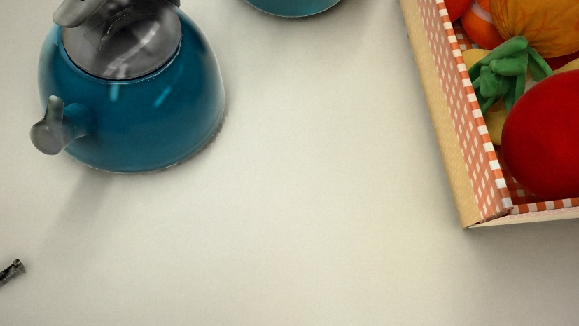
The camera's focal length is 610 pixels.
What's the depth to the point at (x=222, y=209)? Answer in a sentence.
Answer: I'd say 15.8 inches.
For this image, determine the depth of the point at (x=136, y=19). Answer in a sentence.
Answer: I'd say 14.5 inches.
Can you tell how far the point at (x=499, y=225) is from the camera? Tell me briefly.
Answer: 16.5 inches.
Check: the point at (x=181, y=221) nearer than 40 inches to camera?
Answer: yes
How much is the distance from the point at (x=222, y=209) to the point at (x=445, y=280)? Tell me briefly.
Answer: Around 6.1 inches.
